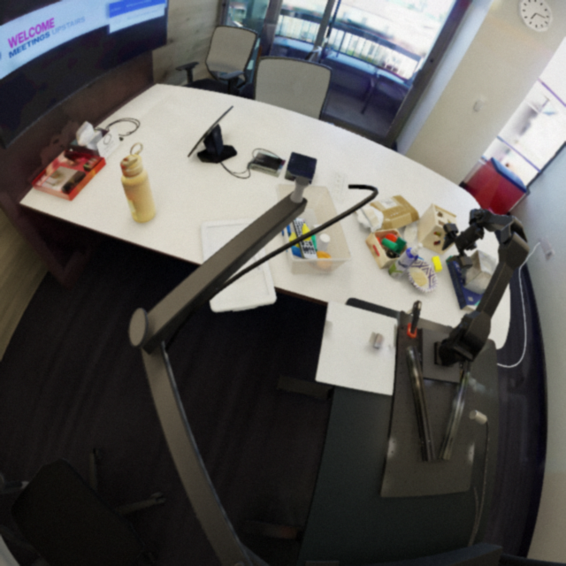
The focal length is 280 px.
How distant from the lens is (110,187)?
3.126 ft

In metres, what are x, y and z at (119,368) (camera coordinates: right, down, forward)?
(-0.887, 0.464, 1.312)

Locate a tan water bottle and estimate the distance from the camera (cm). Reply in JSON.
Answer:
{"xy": [133, 190], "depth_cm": 76.0}

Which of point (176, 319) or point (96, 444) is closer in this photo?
point (176, 319)

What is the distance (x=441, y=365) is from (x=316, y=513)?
49.2 cm

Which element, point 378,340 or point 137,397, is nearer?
point 378,340

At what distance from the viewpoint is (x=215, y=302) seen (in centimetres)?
81.0

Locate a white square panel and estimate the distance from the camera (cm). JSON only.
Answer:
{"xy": [350, 337], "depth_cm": 68.4}

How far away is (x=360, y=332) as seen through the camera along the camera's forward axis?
0.69m

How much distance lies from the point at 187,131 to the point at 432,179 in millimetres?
1381

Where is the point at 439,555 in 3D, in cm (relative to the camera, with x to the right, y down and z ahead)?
(40.7, 71.2, 40.4)

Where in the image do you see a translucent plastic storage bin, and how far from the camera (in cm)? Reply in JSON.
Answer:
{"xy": [339, 243], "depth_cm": 92.1}

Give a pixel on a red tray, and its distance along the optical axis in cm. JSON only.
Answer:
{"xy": [78, 161], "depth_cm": 98.8}

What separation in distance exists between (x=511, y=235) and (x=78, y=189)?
1.48 m

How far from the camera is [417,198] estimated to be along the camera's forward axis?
1294 millimetres

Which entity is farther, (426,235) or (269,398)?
(269,398)

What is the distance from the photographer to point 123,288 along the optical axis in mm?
1530

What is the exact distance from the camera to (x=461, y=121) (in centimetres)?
195.3

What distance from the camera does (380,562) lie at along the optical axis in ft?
1.34

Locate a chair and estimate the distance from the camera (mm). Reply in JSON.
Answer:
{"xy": [57, 500], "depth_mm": 567}

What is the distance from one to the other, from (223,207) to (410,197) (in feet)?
3.02

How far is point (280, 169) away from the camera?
116.6 cm
